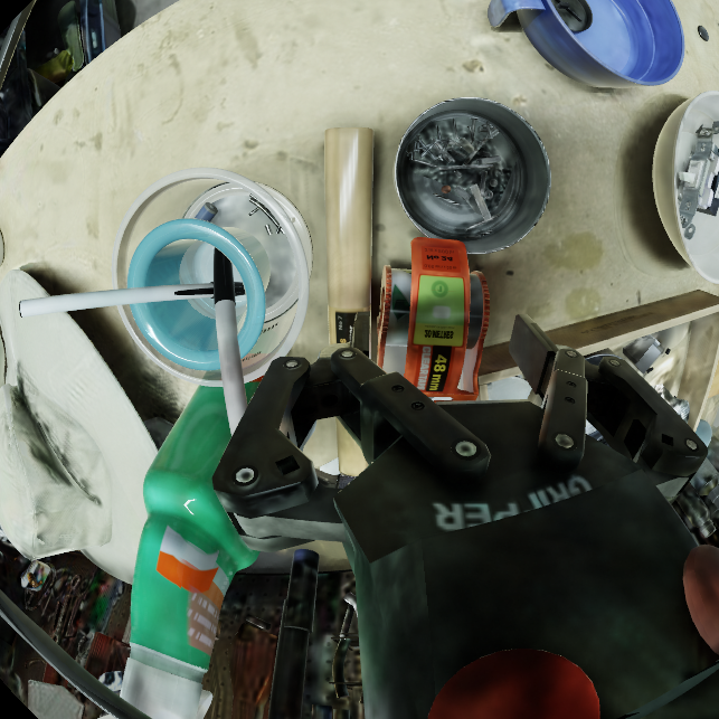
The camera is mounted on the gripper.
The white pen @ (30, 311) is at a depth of 11.3 centimetres.
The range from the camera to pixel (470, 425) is 8.8 centimetres.
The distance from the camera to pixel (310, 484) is 7.4 centimetres.
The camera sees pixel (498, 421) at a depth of 8.9 centimetres.
